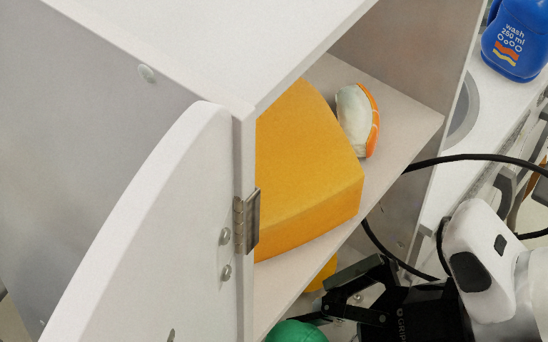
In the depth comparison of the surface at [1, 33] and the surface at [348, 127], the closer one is the surface at [1, 33].
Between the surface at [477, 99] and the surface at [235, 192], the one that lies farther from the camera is the surface at [477, 99].
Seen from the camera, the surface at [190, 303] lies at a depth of 32 cm.
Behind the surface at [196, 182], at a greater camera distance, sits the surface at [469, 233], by 27 cm.
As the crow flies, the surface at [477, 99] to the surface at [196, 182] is 60 cm.
